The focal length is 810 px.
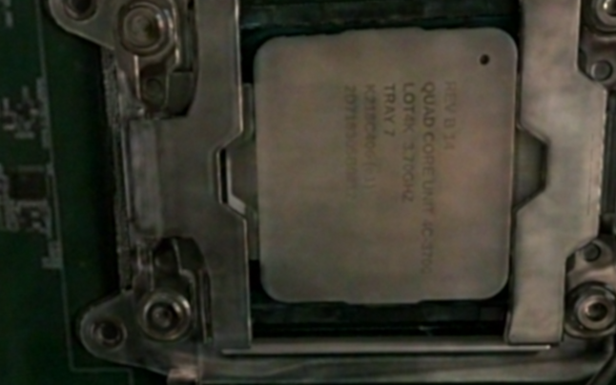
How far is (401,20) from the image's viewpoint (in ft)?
0.422

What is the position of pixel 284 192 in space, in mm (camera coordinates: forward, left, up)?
(128, 4, 0)

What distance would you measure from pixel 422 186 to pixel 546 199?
19 mm

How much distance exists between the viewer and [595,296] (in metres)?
0.133

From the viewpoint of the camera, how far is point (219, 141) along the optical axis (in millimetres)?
126

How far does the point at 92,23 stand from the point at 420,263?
0.212 ft

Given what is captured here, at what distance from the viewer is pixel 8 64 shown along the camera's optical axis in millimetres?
130

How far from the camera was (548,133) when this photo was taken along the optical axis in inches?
5.03

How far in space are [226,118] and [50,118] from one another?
31 millimetres

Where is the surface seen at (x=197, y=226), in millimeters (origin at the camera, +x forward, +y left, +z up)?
(129, 18, -5)

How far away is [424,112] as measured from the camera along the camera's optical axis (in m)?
0.126

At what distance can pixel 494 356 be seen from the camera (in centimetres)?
14.0

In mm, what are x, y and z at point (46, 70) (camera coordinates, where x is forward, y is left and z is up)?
(131, 43, 20)

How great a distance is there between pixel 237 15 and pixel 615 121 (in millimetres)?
59

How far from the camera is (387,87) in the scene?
125mm

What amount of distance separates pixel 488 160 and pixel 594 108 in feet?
0.055

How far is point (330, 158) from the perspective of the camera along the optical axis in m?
0.127
